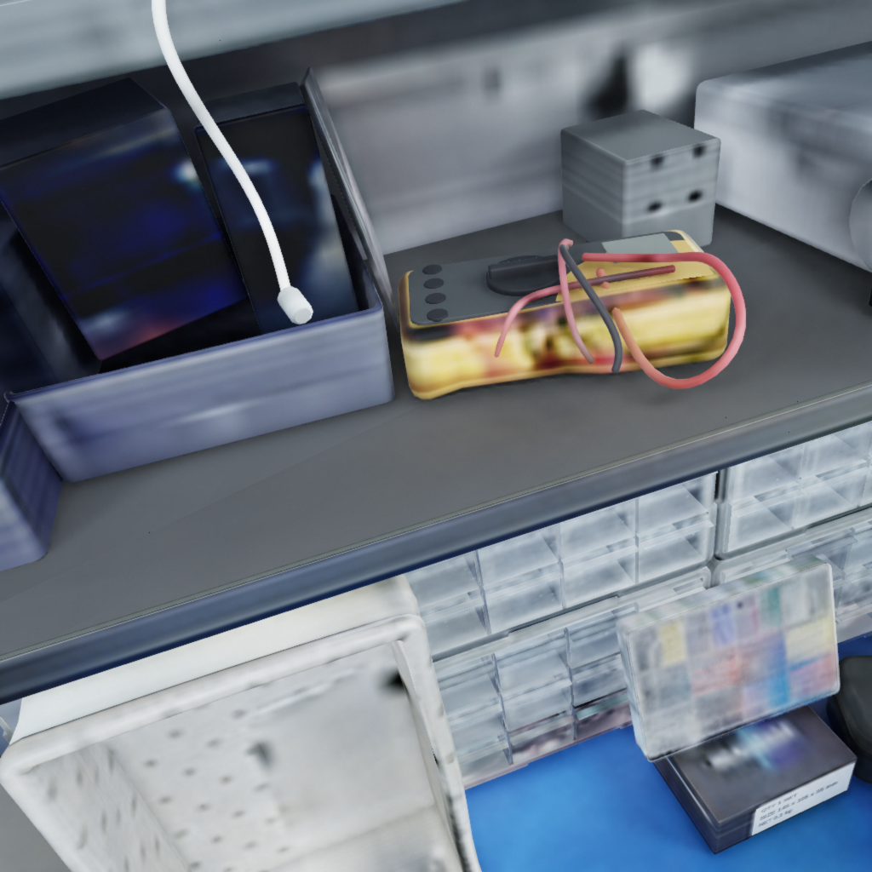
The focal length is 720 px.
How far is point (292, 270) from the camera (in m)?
0.398
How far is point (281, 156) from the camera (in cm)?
36.7
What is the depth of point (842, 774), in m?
0.614
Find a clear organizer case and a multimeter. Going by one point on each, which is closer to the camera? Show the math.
Clear organizer case: pixel (691, 643), depth ≈ 60.2 cm
Multimeter: pixel (557, 309), depth ≈ 37.7 cm
Depths: 37.7 < 60.2
Closer to the camera: multimeter
